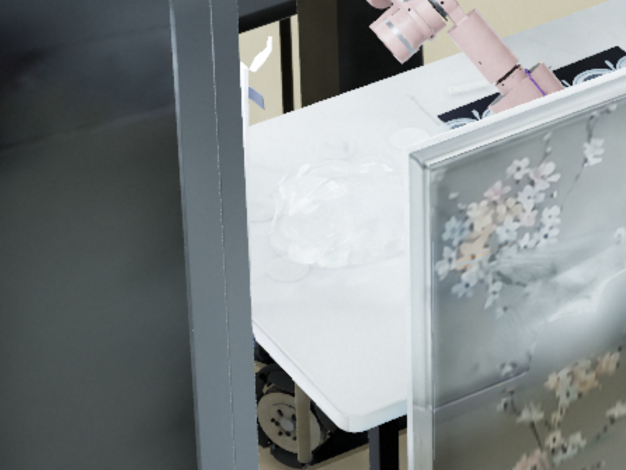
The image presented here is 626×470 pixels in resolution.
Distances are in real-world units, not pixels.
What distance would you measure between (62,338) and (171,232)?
167mm

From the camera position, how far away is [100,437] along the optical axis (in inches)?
151.30

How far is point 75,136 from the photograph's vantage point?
3.601m

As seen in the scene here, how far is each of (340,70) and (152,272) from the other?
1.160m

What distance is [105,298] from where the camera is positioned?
12.271 ft

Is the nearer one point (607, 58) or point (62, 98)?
point (62, 98)

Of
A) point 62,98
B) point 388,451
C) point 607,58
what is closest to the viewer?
point 62,98

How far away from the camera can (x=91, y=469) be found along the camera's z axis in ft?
12.671

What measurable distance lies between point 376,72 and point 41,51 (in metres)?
1.416

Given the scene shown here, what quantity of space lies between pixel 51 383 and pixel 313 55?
4.156 feet

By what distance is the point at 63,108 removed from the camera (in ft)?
11.724

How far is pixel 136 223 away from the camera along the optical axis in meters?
3.708

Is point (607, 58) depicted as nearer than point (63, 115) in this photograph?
No

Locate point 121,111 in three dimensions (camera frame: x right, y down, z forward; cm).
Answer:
(-20.2, -13.0, 361.6)

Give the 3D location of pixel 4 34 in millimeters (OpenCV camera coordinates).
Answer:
(-313, -204, 3484)

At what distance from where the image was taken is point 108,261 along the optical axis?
3715 millimetres

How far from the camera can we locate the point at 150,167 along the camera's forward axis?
3.677m
